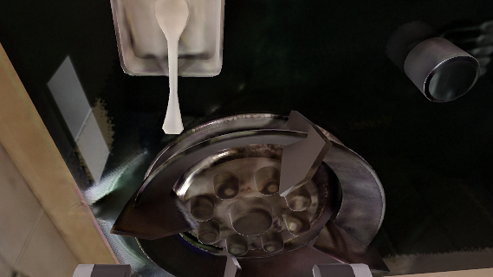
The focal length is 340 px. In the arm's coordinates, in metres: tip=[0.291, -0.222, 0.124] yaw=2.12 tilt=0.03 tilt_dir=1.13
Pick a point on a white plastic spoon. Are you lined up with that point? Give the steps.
White plastic spoon: at (170, 18)
Where the gripper would land: (214, 48)
Offset right in the picture ≈ -0.029 m
Offset up in the picture ≈ 0.022 m
Picture right, in the arm's axes = (cos(yaw), sin(yaw)) = (cos(2.12), sin(2.12)) = (-0.522, 0.853)
Picture up, in the arm's axes = (-sin(yaw), cos(yaw)) = (-0.853, -0.522)
Move = offset right × picture right + offset up × picture up = -0.029 × (-0.522, 0.853) + 0.022 × (-0.853, -0.522) = (-0.004, -0.036) m
New position = tip + move = (0.291, -0.222) + (-0.004, -0.036) = (0.287, -0.258) m
Length of the move = √((-0.004)² + (-0.036)²) = 0.036 m
Lined up (within 0.02 m)? 0.036 ≥ 0.02, so no
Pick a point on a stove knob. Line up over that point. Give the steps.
Stove knob: at (444, 76)
Where the gripper would land: (214, 48)
Offset right in the picture ≈ 0.164 m
Offset up in the picture ≈ -0.017 m
Picture right, in the arm's axes = (cos(yaw), sin(yaw)) = (cos(2.12), sin(2.12)) = (-0.522, 0.853)
Picture up, in the arm's axes = (-sin(yaw), cos(yaw)) = (-0.853, -0.522)
Move = offset right × picture right + offset up × picture up = 0.164 × (-0.522, 0.853) + (-0.017) × (-0.853, -0.522) = (-0.071, 0.149) m
New position = tip + move = (0.291, -0.222) + (-0.071, 0.149) = (0.220, -0.073) m
Length of the move = √((-0.071)² + 0.149²) = 0.165 m
Lined up before moving (within 0.02 m)? 0.165 ≥ 0.02, so no
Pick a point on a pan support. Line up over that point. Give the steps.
Pan support: at (366, 205)
Where the gripper would land: (214, 48)
Offset right in the picture ≈ 0.144 m
Offset up in the picture ≈ -0.152 m
Picture right, in the arm's axes = (cos(yaw), sin(yaw)) = (cos(2.12), sin(2.12)) = (-0.522, 0.853)
Picture up, in the arm's axes = (-sin(yaw), cos(yaw)) = (-0.853, -0.522)
Move = offset right × picture right + offset up × picture up = 0.144 × (-0.522, 0.853) + (-0.152) × (-0.853, -0.522) = (0.054, 0.202) m
New position = tip + move = (0.291, -0.222) + (0.054, 0.202) = (0.345, -0.020) m
Length of the move = √(0.054² + 0.202²) = 0.209 m
Lined up before moving (within 0.02 m)? 0.209 ≥ 0.02, so no
